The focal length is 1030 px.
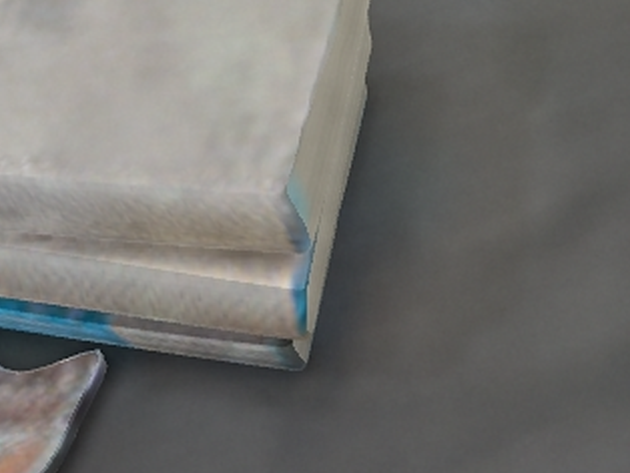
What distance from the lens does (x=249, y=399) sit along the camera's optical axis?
14.63 inches

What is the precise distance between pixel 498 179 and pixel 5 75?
0.614 feet

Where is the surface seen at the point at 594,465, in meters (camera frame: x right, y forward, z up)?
(0.092, 0.330, -0.076)

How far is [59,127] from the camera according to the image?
359mm

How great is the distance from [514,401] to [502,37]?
191 millimetres

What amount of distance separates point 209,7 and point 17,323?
13.6 centimetres

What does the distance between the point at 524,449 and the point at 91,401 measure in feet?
0.511

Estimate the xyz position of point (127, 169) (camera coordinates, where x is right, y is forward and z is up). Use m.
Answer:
(-0.059, 0.342, 0.021)

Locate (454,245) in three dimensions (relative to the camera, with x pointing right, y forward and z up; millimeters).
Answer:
(54, 398, -3)

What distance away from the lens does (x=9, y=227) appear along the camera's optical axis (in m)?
0.363

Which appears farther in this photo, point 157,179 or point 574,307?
point 574,307

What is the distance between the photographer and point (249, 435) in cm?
36.2

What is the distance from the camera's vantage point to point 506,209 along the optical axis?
0.405 metres

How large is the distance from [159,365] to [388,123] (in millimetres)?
143

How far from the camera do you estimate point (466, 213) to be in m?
0.407

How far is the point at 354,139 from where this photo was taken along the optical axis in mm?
437

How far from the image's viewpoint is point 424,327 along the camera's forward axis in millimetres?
377

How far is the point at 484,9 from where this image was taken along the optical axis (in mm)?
483

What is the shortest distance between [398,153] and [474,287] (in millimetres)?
78
